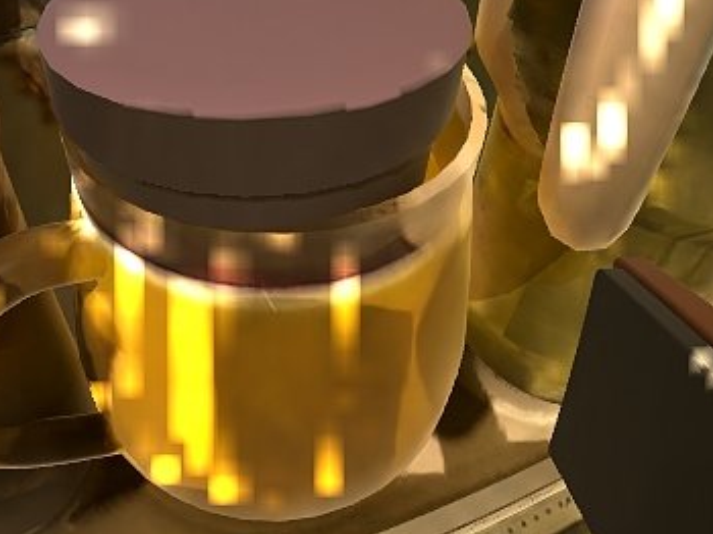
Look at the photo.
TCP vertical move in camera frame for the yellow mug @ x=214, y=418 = down
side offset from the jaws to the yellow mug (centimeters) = left 0.9
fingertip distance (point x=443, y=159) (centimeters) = 6.7
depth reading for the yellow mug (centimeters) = 10.4
